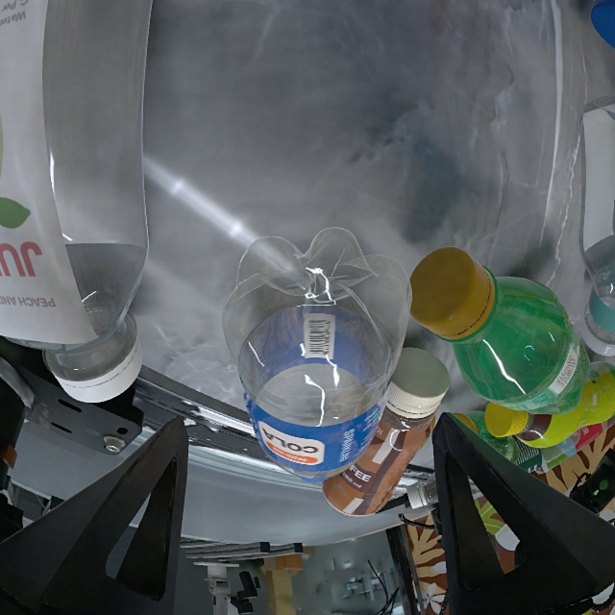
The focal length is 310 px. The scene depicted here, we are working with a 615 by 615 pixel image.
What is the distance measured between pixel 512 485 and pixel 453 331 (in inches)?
2.06

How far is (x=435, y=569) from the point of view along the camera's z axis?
0.549m

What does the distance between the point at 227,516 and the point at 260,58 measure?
512 mm

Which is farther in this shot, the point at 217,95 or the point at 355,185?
the point at 355,185

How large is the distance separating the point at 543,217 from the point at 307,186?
11.7 centimetres

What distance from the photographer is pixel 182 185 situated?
0.313 ft

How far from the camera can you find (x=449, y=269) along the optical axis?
93 millimetres

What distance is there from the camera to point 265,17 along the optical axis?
0.206ft

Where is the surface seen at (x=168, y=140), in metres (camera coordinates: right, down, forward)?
(-0.045, -0.054, 0.084)

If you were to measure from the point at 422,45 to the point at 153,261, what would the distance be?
12.6 cm

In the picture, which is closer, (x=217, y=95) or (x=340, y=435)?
(x=217, y=95)

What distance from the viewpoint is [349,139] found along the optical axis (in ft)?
0.303

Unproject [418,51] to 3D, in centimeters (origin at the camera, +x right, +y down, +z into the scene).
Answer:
(3.6, -8.3, 7.2)

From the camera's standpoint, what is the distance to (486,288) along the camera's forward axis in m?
0.088

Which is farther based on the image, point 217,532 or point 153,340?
point 217,532

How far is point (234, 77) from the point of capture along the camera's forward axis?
7.4cm

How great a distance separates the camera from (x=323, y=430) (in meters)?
0.094

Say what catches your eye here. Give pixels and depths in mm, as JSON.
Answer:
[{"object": "clear plastic bottle", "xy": [324, 351], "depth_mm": 70}, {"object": "green plastic bottle", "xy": [517, 353], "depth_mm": 97}]
